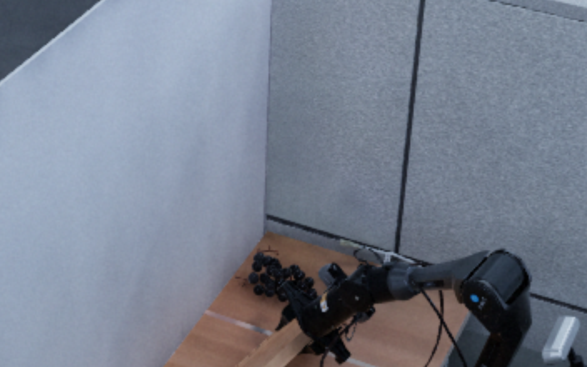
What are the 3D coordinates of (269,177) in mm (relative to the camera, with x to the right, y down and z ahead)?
(-47, -11, 2529)

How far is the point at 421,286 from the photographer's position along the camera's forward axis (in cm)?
192.4

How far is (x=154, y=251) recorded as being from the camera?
211.1cm

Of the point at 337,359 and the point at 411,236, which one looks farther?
the point at 411,236

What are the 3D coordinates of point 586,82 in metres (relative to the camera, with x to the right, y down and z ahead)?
(0.485, -0.167, 2.127)

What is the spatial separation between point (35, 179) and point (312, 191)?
0.897 m

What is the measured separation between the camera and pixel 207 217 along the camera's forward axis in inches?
90.05

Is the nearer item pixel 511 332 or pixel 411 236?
pixel 511 332

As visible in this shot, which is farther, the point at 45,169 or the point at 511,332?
the point at 511,332

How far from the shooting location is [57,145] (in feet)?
5.622

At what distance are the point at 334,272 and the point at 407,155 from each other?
0.334 m

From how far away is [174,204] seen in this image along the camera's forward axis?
2.132 metres

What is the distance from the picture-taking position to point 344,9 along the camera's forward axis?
2245 mm

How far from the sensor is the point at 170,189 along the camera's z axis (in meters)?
2.102

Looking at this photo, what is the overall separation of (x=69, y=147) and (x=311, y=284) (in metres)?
0.787

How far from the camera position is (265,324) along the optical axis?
7.819 feet

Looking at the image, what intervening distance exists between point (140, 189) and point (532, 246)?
2.530 ft
